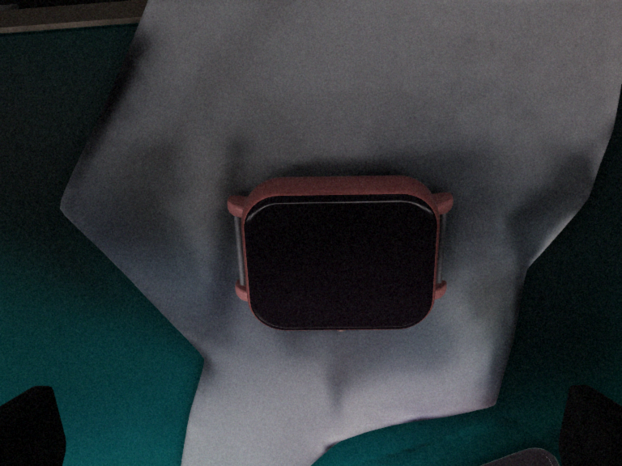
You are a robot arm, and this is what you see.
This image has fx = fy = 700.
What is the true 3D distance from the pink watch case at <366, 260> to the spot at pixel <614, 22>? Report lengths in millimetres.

roughly 75mm

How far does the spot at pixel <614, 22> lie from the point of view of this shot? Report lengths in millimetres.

Depth: 151mm.

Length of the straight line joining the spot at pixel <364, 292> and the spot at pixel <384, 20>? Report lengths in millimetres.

I get 63mm.

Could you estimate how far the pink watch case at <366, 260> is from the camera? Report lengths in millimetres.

I'd estimate 165mm.

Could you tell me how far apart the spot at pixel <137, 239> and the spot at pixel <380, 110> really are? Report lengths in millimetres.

Straight line: 70mm.

